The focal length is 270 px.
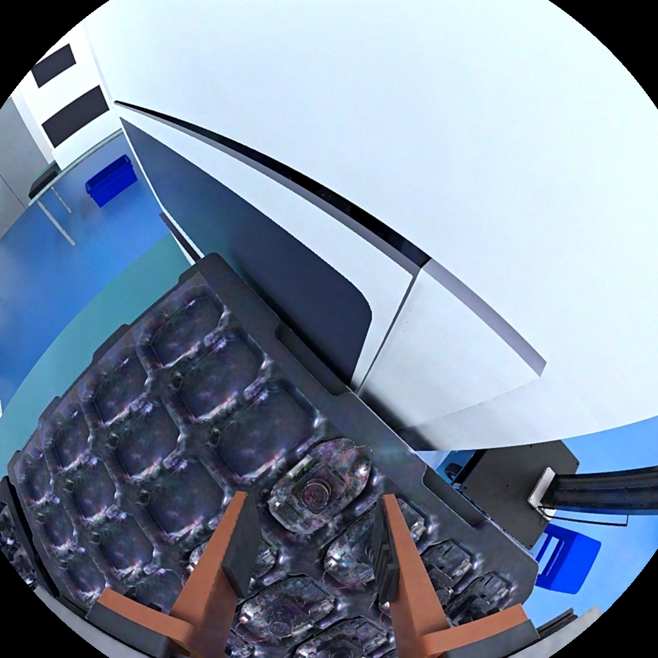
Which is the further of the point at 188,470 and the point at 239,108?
the point at 188,470

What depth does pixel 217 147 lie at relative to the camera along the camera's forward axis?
0.360ft

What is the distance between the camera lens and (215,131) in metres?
0.111

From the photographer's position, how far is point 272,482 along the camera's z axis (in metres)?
0.146

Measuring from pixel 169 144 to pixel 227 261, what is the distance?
131 mm

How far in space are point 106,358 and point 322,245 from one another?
0.675 feet

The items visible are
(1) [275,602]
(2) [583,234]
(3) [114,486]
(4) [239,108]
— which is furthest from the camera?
(3) [114,486]

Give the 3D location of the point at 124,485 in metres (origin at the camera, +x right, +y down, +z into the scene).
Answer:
(-0.146, 0.112, 0.133)

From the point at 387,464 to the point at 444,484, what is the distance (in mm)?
46

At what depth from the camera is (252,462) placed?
15.7cm

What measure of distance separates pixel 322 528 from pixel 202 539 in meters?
0.081

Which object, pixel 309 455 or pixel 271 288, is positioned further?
pixel 271 288

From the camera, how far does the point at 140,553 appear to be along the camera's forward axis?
0.118 metres

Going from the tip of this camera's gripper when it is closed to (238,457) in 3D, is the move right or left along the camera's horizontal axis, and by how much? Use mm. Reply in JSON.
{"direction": "left", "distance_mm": 53}

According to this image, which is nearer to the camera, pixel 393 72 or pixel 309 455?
pixel 393 72

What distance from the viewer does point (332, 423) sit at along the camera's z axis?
0.521 feet

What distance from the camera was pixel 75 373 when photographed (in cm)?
58.0

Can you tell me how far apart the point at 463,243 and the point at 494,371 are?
0.132 ft

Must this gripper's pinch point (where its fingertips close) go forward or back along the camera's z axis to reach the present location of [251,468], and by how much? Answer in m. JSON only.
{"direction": "forward", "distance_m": 0.064}

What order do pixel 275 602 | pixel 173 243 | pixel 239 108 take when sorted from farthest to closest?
pixel 173 243 → pixel 275 602 → pixel 239 108

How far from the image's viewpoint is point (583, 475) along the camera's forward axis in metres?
0.574

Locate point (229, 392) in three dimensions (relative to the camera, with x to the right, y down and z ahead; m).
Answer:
(-0.069, 0.044, 0.176)

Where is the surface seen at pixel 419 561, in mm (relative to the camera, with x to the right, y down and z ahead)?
(27, 69, 57)

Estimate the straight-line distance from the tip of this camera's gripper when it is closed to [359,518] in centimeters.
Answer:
6.9

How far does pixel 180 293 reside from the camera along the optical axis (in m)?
0.197

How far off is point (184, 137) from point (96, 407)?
21.7 centimetres

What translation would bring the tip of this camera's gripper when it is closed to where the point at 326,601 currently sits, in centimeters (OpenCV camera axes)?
(0.4, 9.4, 1.9)
